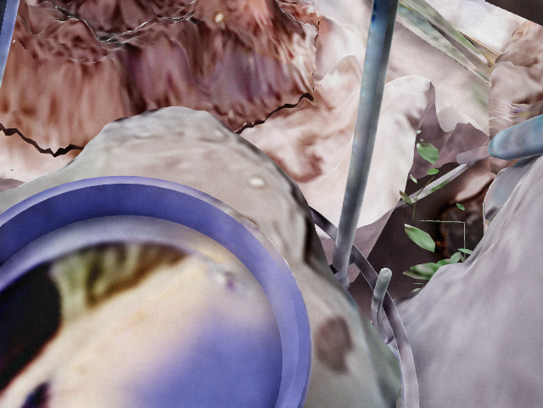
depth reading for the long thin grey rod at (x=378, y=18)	0.206m
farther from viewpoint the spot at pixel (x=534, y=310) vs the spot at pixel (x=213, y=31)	The spot at pixel (x=213, y=31)
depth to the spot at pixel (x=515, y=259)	0.280m
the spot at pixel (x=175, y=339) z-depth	0.172m
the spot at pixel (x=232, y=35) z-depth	0.520m
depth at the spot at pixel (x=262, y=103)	0.532m
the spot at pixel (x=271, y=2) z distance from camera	0.551m
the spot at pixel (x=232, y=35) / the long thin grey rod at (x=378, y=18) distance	0.331m
